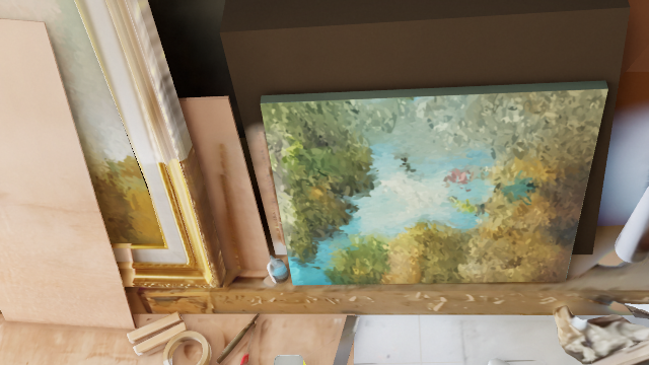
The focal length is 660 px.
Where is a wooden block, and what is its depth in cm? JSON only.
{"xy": [144, 346], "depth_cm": 147.9}
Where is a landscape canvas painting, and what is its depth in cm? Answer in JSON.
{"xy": [424, 177], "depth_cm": 125.2}
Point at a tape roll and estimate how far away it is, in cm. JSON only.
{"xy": [173, 341], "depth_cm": 146.7}
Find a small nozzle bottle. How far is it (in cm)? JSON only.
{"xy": [279, 271], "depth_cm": 140.6}
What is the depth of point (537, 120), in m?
1.16
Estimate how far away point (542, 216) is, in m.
1.27
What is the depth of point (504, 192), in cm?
124.9
